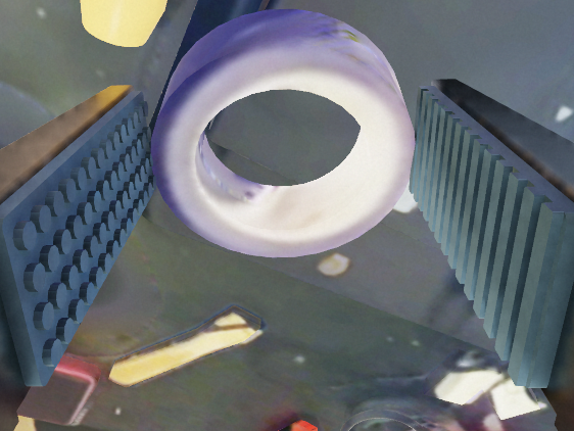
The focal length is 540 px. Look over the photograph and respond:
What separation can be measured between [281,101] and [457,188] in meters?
0.099

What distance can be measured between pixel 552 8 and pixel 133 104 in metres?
0.121

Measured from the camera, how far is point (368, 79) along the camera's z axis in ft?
0.325

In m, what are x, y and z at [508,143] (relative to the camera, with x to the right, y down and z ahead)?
(0.029, -0.009, 0.071)

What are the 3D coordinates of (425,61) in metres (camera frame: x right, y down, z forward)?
(0.042, -0.046, 0.164)

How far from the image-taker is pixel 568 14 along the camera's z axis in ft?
0.504

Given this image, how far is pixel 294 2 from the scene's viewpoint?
0.152 metres

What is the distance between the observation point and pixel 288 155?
7.41 inches

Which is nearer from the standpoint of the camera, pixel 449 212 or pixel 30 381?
pixel 30 381

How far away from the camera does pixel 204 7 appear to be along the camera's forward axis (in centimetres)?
16.9

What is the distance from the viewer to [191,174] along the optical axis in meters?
0.113

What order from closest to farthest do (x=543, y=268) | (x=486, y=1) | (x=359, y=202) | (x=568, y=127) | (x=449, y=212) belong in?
1. (x=543, y=268)
2. (x=449, y=212)
3. (x=359, y=202)
4. (x=486, y=1)
5. (x=568, y=127)

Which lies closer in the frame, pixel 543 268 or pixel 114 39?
pixel 543 268

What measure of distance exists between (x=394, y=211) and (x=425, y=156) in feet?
0.344

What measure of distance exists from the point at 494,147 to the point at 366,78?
0.034 metres

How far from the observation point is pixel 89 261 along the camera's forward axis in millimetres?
77

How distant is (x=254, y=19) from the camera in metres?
0.104
